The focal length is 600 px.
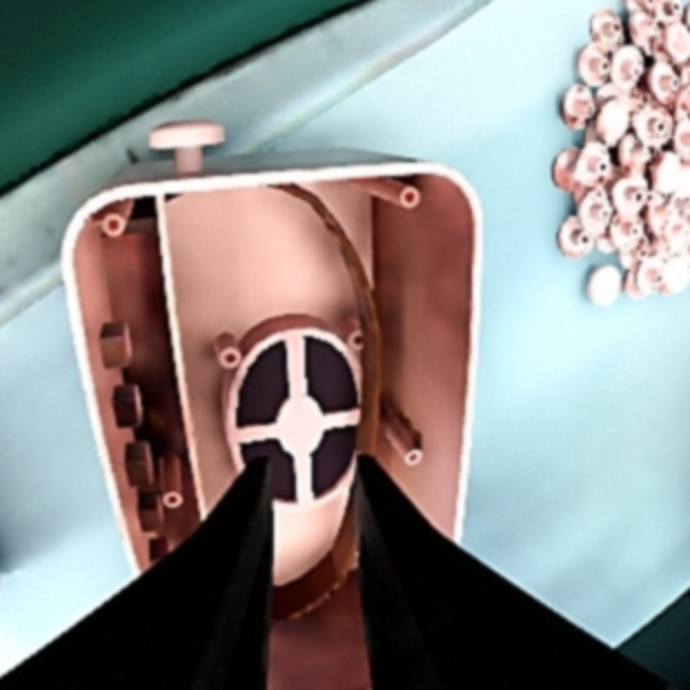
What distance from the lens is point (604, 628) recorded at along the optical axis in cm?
33.4

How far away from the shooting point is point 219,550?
0.235ft

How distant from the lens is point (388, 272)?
0.176 m

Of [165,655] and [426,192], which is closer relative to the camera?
[165,655]

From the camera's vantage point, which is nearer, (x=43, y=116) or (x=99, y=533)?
(x=43, y=116)

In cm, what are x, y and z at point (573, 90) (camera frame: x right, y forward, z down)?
(7.9, 17.9, -8.4)

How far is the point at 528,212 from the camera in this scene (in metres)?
0.197

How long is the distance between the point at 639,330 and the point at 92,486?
22.4 cm

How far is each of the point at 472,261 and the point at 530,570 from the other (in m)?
0.210

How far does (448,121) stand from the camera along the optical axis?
17.6 cm

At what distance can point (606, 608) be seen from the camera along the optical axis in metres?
0.323

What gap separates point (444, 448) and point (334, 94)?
106 millimetres

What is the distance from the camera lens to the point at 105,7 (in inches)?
6.01

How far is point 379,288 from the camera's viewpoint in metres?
0.185

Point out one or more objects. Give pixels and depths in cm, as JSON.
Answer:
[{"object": "brown strap", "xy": [370, 355], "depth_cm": 16.8}]

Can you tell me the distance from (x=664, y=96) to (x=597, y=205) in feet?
0.162

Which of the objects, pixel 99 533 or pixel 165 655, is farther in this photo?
pixel 99 533

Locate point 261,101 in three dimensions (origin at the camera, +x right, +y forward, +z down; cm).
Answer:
(-2.4, 16.0, -7.0)
